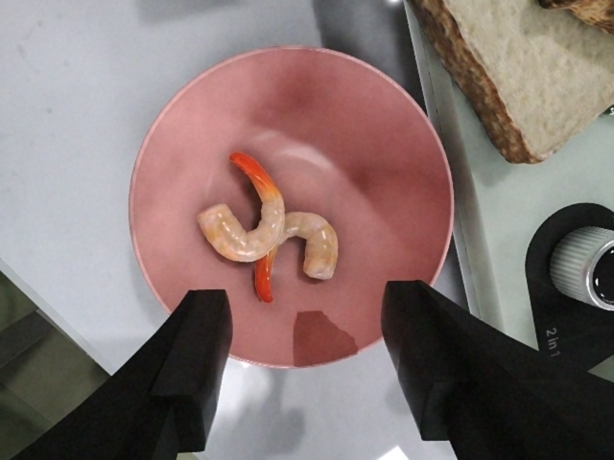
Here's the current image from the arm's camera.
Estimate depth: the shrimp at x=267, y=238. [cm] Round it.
17 cm
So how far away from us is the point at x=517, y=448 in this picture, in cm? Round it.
6 cm
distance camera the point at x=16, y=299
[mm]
602 mm
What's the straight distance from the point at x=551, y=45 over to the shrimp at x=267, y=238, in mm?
136 mm
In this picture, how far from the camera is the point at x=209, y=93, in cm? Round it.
14 cm
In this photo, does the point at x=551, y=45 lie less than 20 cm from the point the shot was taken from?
yep
